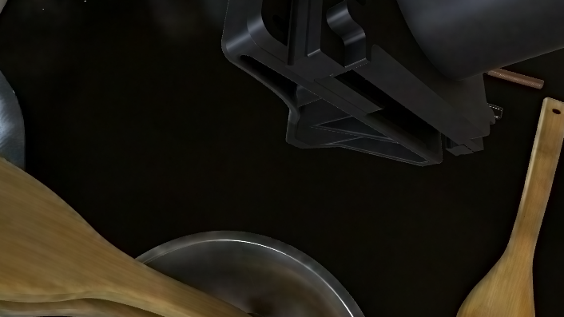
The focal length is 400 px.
Query: How much distance separates the camera from the point at column 91, row 59? Tell me briefly.
Result: Approximately 49.9 centimetres.
Query: closer to camera: the point at column 208, row 124 or the flat wooden spatula at pixel column 5, row 244? Answer in a sentence.
Result: The flat wooden spatula at pixel column 5, row 244 is closer.
Query: which one is more distant the point at column 10, row 77 or the point at column 74, row 251
Tell me briefly.
Result: Looks like the point at column 10, row 77.
Query: If I'm looking through this camera, how far away is the point at column 53, row 176? Tell me briefly.
Result: Roughly 41.3 centimetres.
Query: Depth reading at the point at column 347, row 64? Answer in a sentence.
Result: It's roughly 8.4 centimetres from the lens.
Query: If I'm looking through this camera, how far away is the point at column 41, row 201? Tell me briefly.
Result: Maybe 16.2 centimetres.
Query: Straight-line distance, the flat wooden spatula at pixel column 5, row 244 to the point at column 208, row 124? Tell me briefly.
Result: approx 30.7 centimetres
